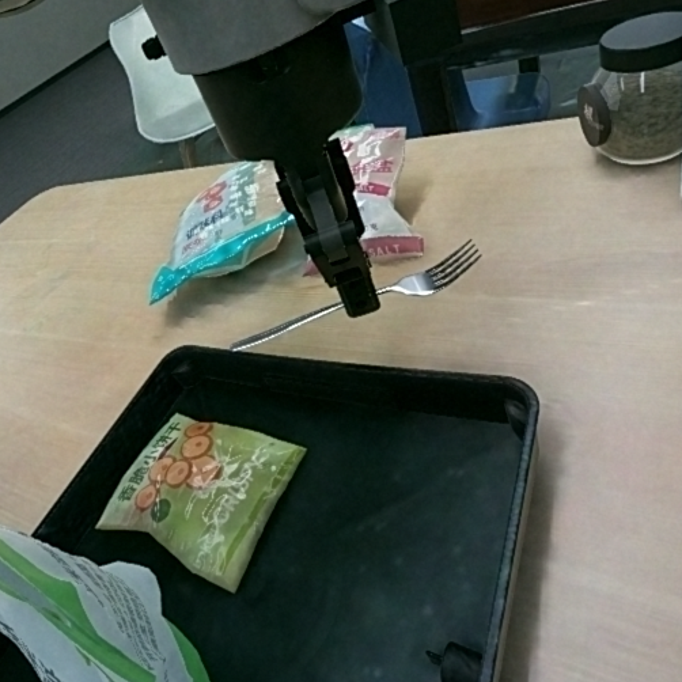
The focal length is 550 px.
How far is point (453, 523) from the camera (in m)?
0.29
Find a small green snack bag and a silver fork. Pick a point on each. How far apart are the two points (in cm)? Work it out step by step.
Small green snack bag: at (190, 507), depth ≈ 32.8 cm
Silver fork: at (416, 288), depth ≈ 34.5 cm
Difference in the image plane ≈ 19.1 cm
Depth difference = 34.5 - 32.8 = 1.7 cm
Total distance = √(difference in the image plane² + depth difference²) = √(19.1² + 1.7²) = 19.2 cm
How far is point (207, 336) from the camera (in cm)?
50.3
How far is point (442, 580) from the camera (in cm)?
26.9
